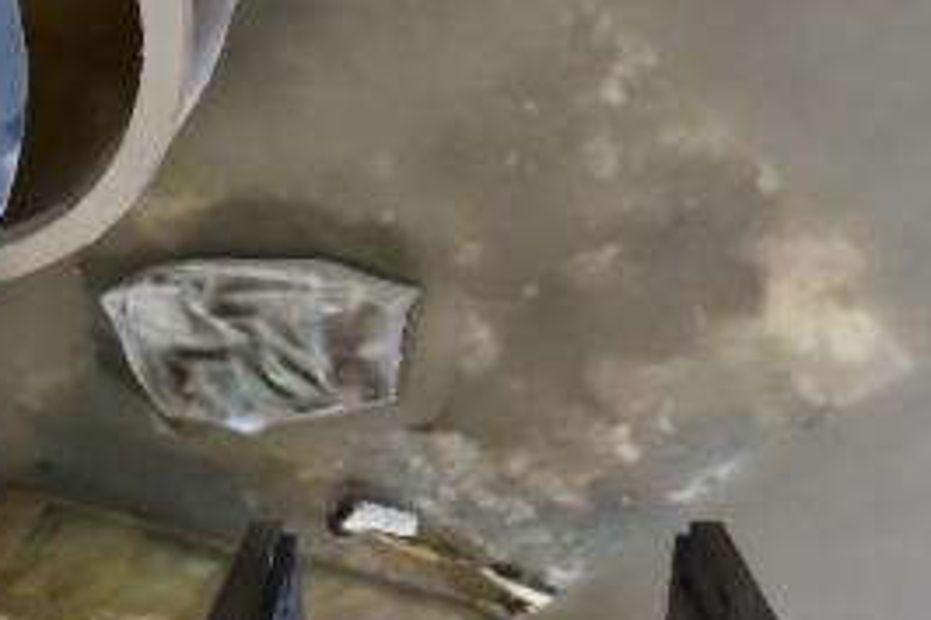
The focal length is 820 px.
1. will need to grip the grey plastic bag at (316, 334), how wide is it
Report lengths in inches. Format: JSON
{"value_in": 9.2}
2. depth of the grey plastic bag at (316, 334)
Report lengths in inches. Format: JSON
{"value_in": 26.9}
